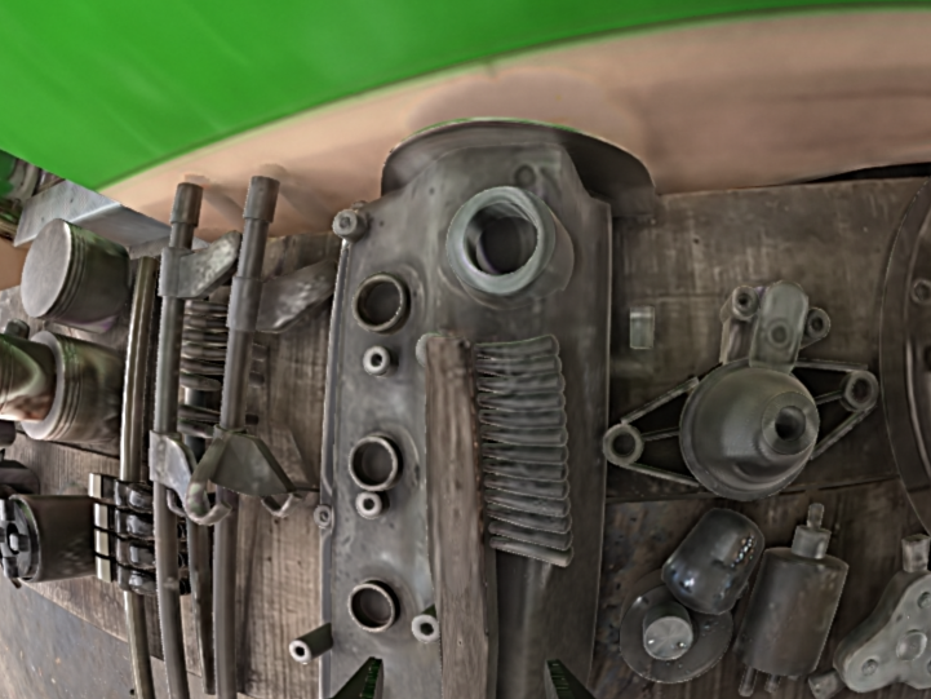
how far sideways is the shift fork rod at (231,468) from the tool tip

left by 119mm

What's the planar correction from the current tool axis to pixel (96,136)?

left by 195mm, up by 190mm

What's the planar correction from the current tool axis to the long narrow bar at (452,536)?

left by 4mm, up by 23mm

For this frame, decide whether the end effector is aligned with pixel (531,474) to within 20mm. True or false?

false

